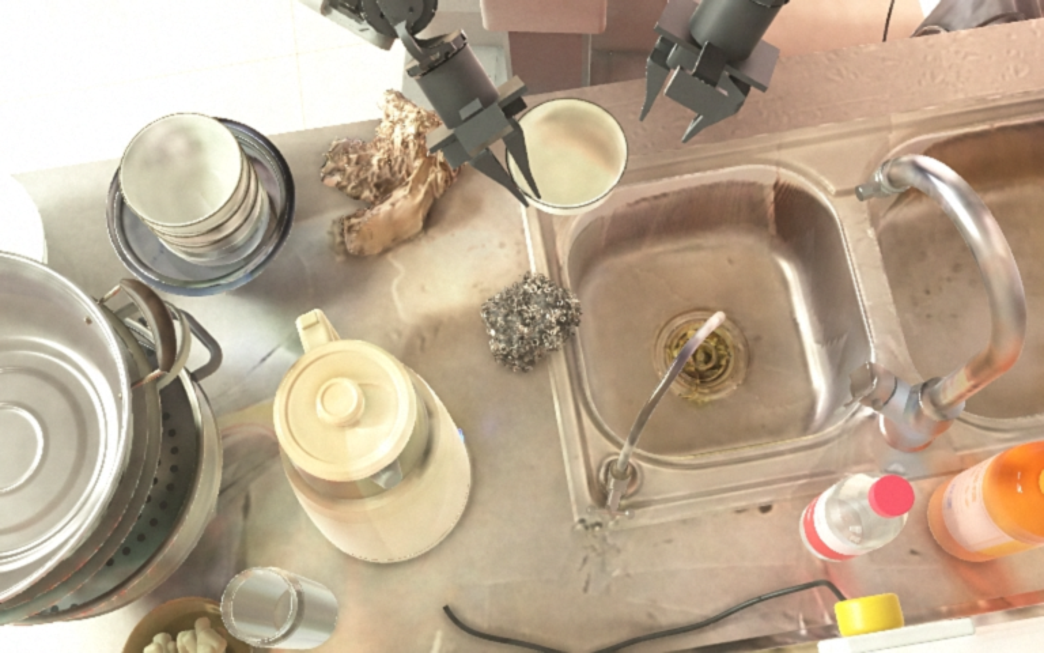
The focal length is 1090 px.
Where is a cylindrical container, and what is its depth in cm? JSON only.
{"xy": [257, 597], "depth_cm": 96.5}
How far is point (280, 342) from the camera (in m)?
1.11
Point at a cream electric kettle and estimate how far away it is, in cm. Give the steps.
Position in the image: (392, 490)
Edges: (299, 500), (421, 378)
Size in the image = √((421 - 299)² + (500 - 378)²) = 173 px
Actual size ≈ 14.3 cm
Depth = focal length × actual size / size in the image = 1090 × 14.3 / 173 = 90.1 cm
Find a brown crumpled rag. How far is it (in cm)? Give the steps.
Position in the image: (398, 143)
Edges: (349, 138), (426, 216)
Size in the image = √((426 - 349)² + (216 - 138)²) = 110 px
Actual size ≈ 11.9 cm
Depth = focal length × actual size / size in the image = 1090 × 11.9 / 110 = 117.9 cm
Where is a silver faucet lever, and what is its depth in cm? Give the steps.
Position in the image: (881, 380)
Edges: (849, 385), (885, 401)
Size in the image = √((885 - 849)² + (401 - 385)²) = 39 px
Actual size ≈ 3.6 cm
Depth = focal length × actual size / size in the image = 1090 × 3.6 / 39 = 100.6 cm
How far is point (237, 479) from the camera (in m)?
1.07
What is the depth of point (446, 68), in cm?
94.6
